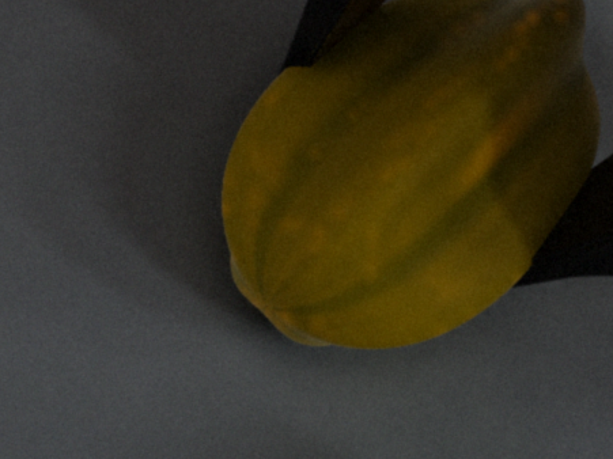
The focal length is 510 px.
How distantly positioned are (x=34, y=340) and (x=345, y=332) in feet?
0.203

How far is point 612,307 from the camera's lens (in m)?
0.155

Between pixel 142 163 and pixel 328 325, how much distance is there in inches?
2.57

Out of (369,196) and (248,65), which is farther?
(248,65)

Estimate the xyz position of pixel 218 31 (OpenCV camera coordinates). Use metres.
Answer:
(-0.025, -0.055, 0.151)

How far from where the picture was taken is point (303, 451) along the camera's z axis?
10.5cm

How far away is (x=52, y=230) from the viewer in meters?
0.109

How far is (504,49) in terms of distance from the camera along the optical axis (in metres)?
0.090

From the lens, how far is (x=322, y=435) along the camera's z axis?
4.25 inches

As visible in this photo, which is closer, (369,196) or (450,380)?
(369,196)

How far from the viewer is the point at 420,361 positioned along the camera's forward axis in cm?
12.4

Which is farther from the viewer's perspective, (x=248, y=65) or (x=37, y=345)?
(x=248, y=65)

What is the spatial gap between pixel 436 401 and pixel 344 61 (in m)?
0.080

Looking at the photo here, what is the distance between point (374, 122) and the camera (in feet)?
0.284

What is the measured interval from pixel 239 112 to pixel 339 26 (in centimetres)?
5.1

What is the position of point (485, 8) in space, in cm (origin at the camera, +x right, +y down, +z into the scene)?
(3.9, -4.7, 11.7)

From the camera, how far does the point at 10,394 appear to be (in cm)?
9.2
